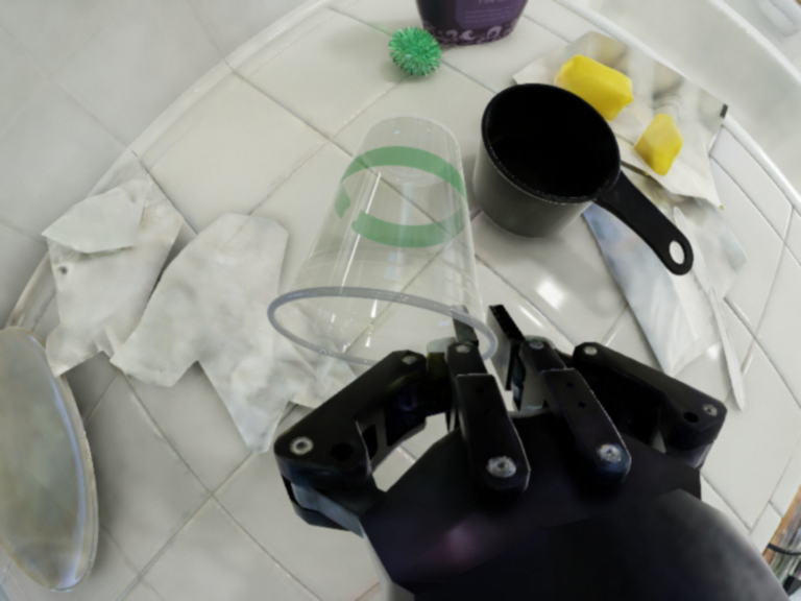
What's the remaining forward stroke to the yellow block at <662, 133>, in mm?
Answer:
about 79 millimetres
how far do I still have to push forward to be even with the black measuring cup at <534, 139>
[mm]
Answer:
about 94 millimetres
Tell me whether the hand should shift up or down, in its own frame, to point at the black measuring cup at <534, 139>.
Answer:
up
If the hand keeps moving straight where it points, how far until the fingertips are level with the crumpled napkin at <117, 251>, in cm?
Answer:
about 4.7 centimetres
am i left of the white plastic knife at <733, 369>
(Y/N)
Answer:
Y
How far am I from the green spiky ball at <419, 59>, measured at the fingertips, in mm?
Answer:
about 197 millimetres
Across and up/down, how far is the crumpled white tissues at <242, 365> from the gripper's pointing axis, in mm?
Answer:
left 125 millimetres, then down 36 millimetres
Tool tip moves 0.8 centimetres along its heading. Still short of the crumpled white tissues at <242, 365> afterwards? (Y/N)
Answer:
Y
